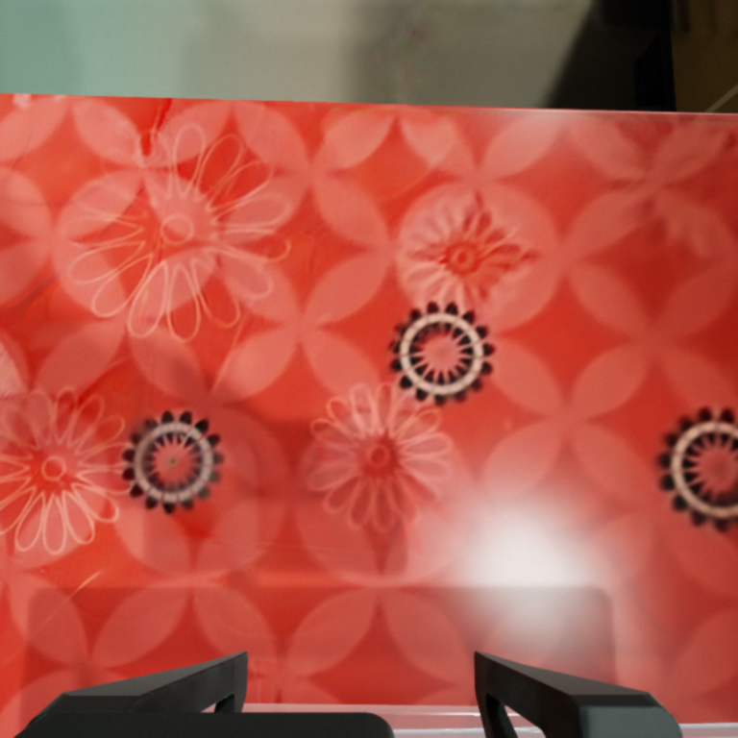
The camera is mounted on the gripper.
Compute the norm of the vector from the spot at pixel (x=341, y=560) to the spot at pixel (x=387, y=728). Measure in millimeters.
141 millimetres.
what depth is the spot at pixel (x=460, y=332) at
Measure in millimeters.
230 millimetres.
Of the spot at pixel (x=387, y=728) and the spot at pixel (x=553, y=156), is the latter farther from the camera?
Yes.
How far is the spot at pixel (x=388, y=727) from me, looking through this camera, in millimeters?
81 millimetres.
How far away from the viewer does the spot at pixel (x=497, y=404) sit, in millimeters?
226 millimetres.
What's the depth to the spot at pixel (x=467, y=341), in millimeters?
230 millimetres.
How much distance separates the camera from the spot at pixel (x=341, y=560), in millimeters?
217 millimetres.
